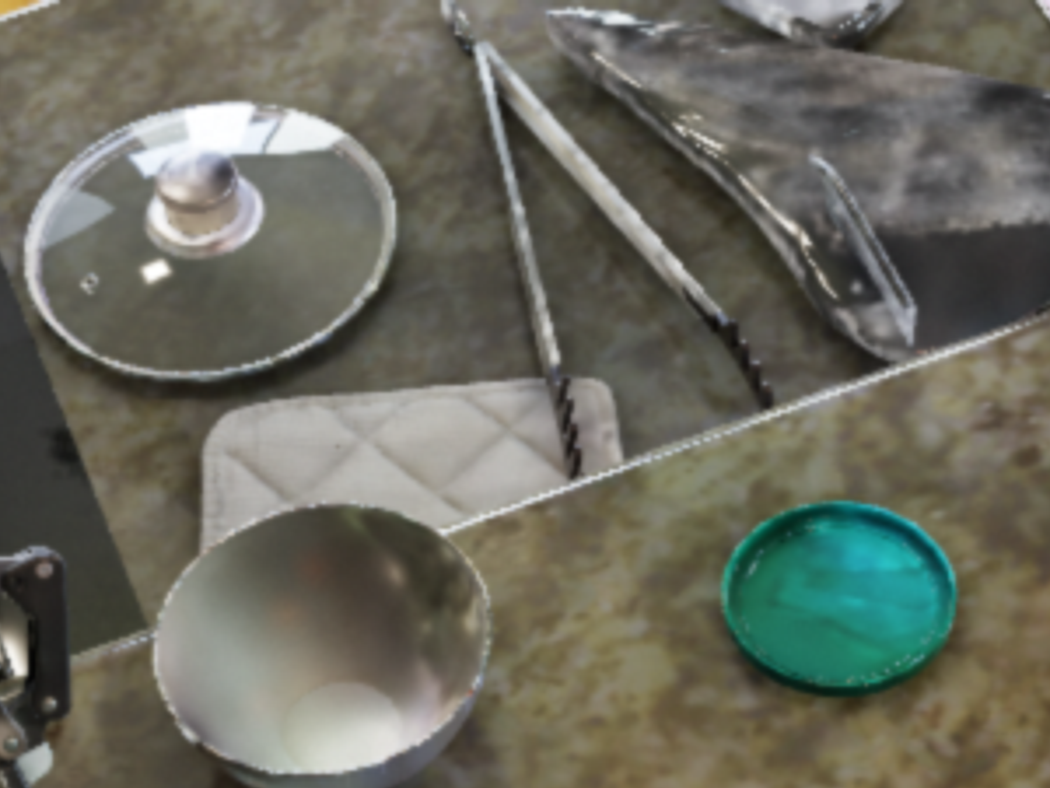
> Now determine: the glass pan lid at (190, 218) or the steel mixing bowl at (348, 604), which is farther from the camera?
I'd go with the glass pan lid.
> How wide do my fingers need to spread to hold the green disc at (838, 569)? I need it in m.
Something like 0.089 metres.
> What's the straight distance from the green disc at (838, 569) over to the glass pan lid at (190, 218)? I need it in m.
Around 0.464 metres, point to point.
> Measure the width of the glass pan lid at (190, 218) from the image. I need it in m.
Just about 0.193 metres.
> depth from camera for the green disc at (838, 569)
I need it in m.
Around 1.089 metres.
